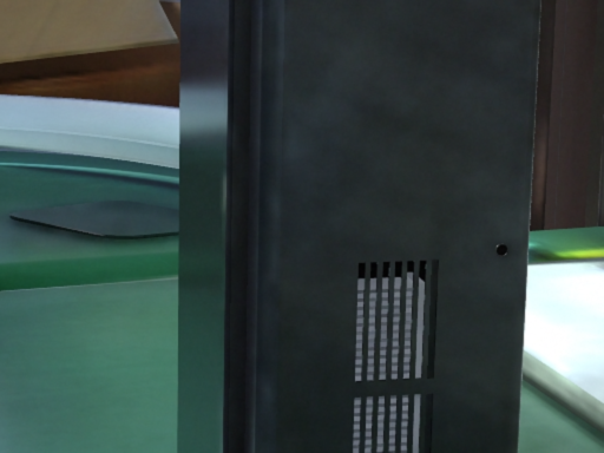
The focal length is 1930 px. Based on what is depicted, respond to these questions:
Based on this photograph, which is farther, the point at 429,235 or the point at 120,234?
the point at 120,234

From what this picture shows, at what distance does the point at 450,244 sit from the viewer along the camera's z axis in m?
0.902

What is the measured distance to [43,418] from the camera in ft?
3.914

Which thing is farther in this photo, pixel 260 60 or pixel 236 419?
pixel 236 419

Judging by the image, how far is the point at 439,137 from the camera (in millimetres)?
889

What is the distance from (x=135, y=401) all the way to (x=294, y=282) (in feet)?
1.192

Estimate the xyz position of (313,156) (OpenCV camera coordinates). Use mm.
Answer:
(5, -32, 877)

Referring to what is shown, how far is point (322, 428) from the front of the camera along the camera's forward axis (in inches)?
35.80

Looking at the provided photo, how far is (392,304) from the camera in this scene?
2.962ft

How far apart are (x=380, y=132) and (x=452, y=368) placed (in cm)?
12.1

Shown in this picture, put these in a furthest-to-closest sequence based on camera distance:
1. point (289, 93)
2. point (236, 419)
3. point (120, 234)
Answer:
point (120, 234)
point (236, 419)
point (289, 93)

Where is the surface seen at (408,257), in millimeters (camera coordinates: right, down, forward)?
(50, 15, 899)

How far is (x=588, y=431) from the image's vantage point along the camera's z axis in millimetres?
1192

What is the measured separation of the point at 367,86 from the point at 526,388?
44.6 cm

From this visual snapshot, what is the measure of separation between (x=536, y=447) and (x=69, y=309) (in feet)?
1.368

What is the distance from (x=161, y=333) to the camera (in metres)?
1.374

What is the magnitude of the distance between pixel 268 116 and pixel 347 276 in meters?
0.085

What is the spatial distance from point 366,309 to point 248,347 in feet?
0.202

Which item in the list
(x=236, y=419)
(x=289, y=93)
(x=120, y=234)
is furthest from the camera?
(x=120, y=234)

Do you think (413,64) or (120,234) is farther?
(120,234)

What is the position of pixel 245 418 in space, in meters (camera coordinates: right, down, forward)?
(-0.027, 0.092, 0.930)

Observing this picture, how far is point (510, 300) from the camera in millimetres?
916

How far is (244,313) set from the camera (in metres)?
0.920
